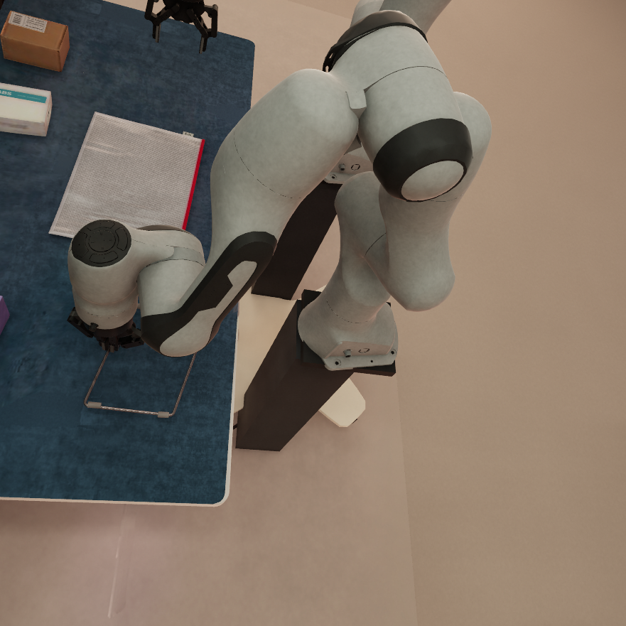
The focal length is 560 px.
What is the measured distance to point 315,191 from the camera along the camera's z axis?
1446 mm

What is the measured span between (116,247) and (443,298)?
0.479 m

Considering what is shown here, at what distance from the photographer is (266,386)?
141.8 centimetres

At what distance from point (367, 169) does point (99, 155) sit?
625 millimetres

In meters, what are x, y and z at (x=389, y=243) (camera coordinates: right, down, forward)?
(0.112, -0.102, 0.810)

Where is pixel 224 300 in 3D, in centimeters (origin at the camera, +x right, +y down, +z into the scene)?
(-10.9, -1.6, 69.4)

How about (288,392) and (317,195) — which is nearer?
(288,392)

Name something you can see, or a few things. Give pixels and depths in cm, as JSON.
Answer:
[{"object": "brown cardboard box", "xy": [43, 41], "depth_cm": 126.5}]

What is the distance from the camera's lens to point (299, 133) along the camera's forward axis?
0.547 m

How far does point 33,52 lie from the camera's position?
1.270 meters

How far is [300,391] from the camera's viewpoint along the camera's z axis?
1321 mm

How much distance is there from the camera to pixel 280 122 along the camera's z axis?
21.66 inches

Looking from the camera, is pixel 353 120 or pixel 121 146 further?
pixel 121 146

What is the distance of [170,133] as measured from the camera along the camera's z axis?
1.319 metres

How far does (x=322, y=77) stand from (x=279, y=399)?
93.4 cm

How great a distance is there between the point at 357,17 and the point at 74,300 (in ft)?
2.643

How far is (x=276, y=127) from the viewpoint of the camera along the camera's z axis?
554 millimetres

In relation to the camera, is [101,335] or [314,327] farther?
[314,327]
